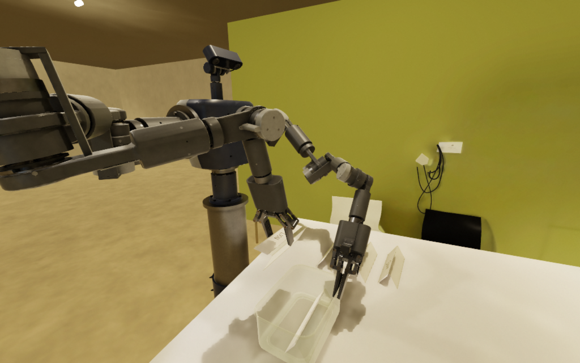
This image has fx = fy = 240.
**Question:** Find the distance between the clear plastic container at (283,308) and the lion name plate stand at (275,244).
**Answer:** about 21.8 centimetres

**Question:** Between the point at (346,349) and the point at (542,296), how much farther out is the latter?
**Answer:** about 16.1 centimetres

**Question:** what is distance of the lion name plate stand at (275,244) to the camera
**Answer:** about 63.7 centimetres

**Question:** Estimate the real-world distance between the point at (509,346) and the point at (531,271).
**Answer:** about 43.3 centimetres

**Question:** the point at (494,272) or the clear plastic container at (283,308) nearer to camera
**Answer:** the clear plastic container at (283,308)

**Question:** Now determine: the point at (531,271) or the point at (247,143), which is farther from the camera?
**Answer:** the point at (531,271)

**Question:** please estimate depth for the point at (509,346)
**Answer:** about 58.9 centimetres

